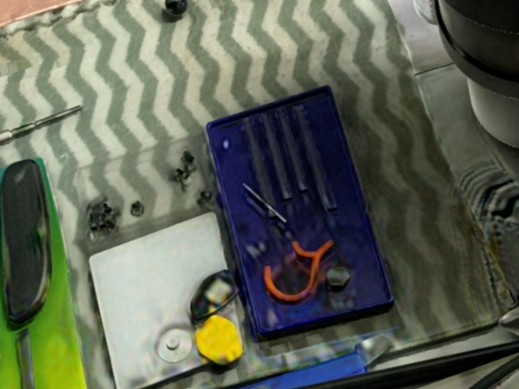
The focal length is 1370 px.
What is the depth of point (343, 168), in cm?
69.2
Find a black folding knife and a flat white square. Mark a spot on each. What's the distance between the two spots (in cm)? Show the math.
Black folding knife: pixel (27, 251), depth ~ 70.5 cm
Flat white square: pixel (137, 294), depth ~ 68.7 cm
Gap in the image plane ~ 6.0 cm
Depth gap = 70.5 - 68.7 = 1.8 cm
Total distance = sqrt(gap in the image plane**2 + depth gap**2) = sqrt(6.0**2 + 1.8**2) = 6.3 cm
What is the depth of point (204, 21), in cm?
75.6
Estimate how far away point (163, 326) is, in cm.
67.6
